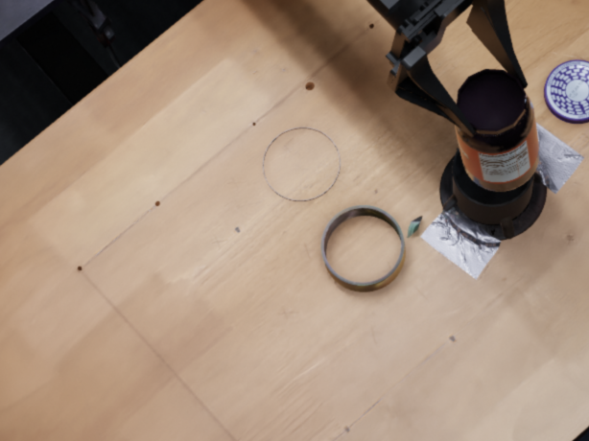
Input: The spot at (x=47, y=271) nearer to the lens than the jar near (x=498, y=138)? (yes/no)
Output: no
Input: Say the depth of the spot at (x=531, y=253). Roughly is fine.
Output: The camera sees the spot at (x=531, y=253) at a depth of 1.8 m.
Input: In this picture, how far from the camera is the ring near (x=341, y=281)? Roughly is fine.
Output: The depth of the ring near (x=341, y=281) is 1.8 m.
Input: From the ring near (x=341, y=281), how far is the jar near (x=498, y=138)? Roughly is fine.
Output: The real-world distance between the ring near (x=341, y=281) and the jar near (x=498, y=138) is approximately 0.3 m.
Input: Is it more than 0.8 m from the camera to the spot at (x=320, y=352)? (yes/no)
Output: yes
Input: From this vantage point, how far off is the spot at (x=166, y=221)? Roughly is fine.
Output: From where the picture was taken, the spot at (x=166, y=221) is about 1.9 m away.
